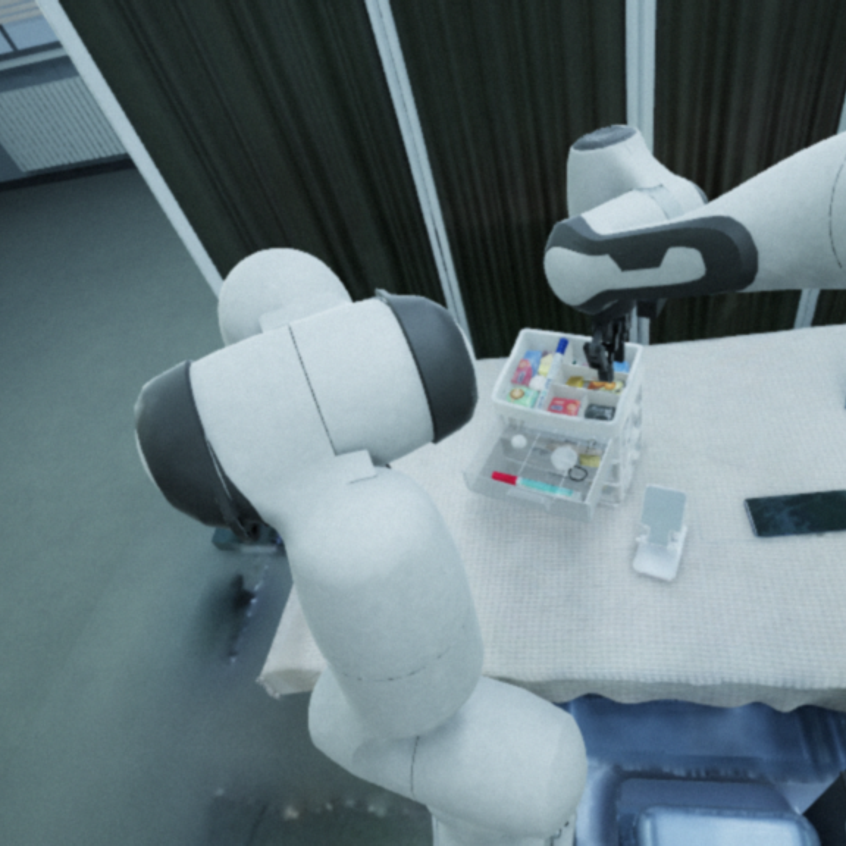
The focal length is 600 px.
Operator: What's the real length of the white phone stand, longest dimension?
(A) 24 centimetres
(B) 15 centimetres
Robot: (B) 15 centimetres
